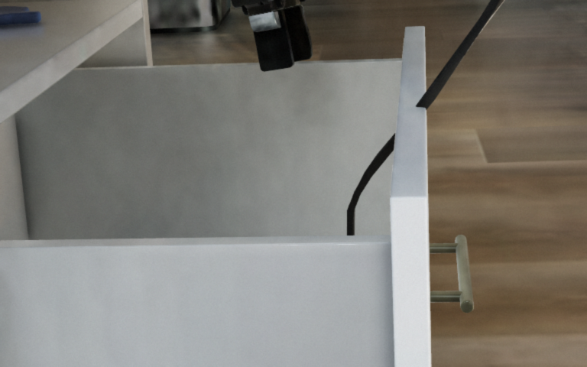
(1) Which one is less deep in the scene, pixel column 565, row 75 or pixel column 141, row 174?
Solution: pixel column 141, row 174
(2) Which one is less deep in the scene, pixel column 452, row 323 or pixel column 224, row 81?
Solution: pixel column 224, row 81
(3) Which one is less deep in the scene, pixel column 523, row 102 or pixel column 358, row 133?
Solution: pixel column 358, row 133
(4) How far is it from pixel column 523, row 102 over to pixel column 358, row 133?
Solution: 1420 mm
